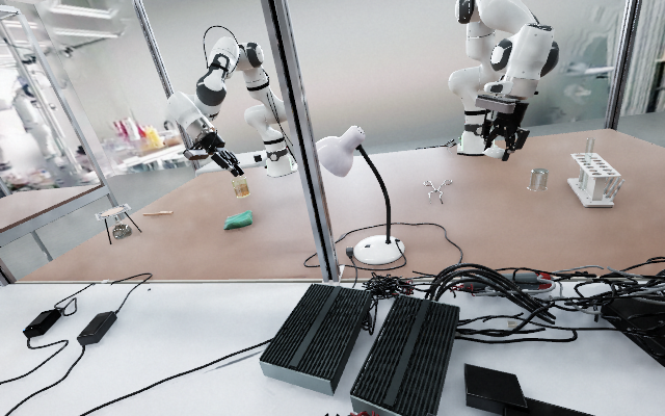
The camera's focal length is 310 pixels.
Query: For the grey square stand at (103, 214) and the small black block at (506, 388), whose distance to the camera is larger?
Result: The grey square stand.
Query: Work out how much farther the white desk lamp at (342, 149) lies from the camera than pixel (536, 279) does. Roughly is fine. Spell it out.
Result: Fifteen centimetres.
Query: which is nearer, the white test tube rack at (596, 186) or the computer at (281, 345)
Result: The computer.
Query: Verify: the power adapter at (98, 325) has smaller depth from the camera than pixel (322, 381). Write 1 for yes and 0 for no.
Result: 0
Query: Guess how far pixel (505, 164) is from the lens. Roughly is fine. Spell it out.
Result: One hundred thirty-four centimetres.
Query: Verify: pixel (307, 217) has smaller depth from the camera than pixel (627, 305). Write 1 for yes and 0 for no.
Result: 0
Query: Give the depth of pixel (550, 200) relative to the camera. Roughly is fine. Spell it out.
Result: One hundred centimetres.
